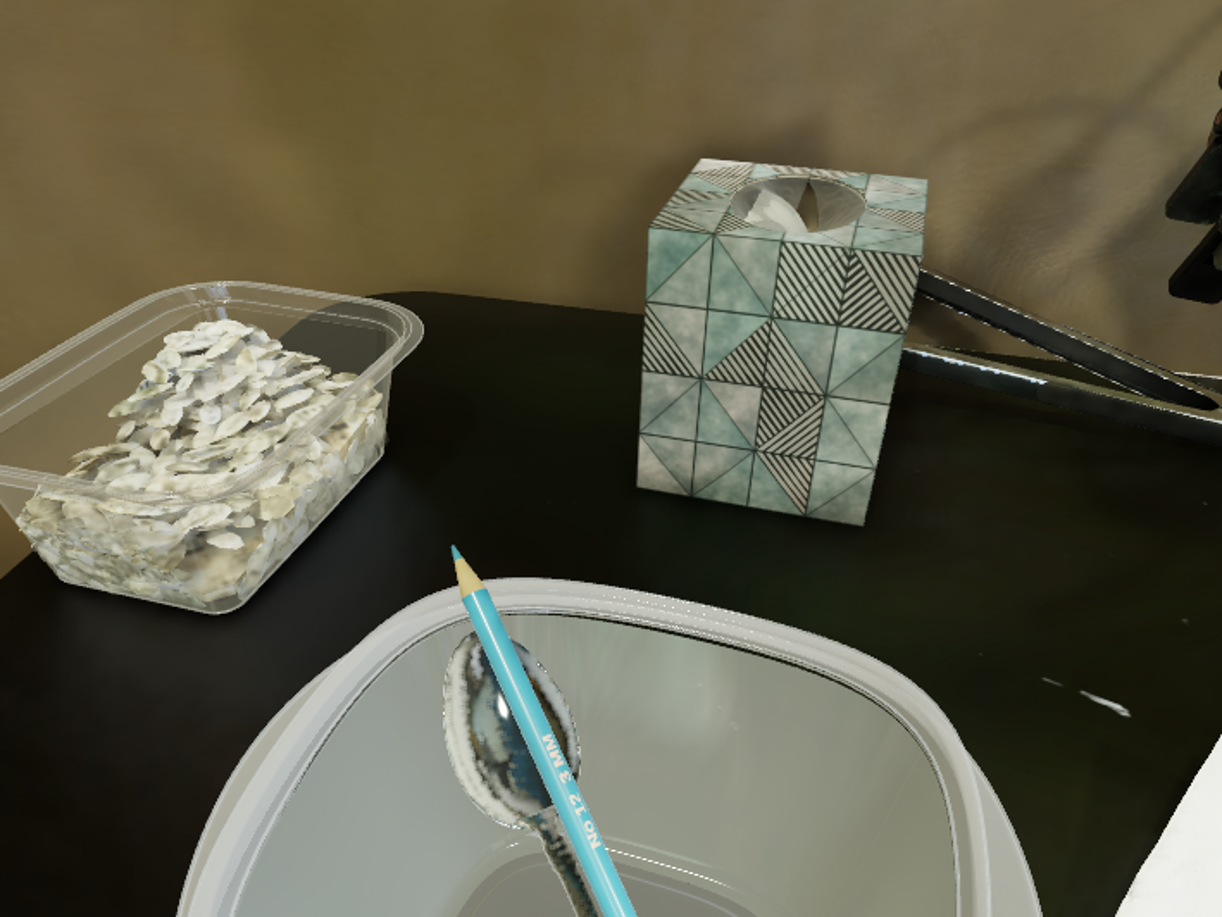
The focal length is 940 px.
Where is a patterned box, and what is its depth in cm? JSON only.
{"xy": [735, 349], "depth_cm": 40.8}
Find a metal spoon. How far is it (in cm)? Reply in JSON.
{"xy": [474, 686], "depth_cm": 26.1}
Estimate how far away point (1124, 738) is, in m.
0.343
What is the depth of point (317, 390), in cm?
45.9
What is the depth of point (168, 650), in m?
0.362
